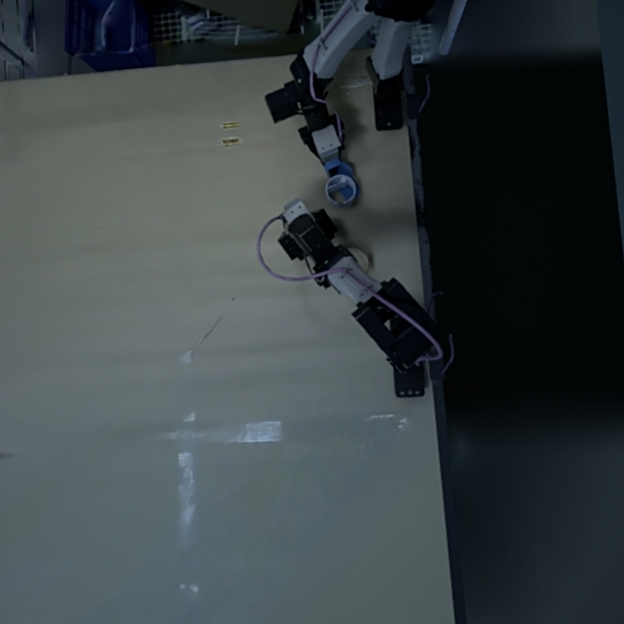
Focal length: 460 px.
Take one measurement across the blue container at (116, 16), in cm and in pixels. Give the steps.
True size ≈ 35.7 cm
Edge pixels: (64, 23), (152, 23)
Size in the image = 152 - 64 = 88 px
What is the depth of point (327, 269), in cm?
90.2
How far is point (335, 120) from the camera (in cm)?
109.1
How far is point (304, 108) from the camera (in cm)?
99.0
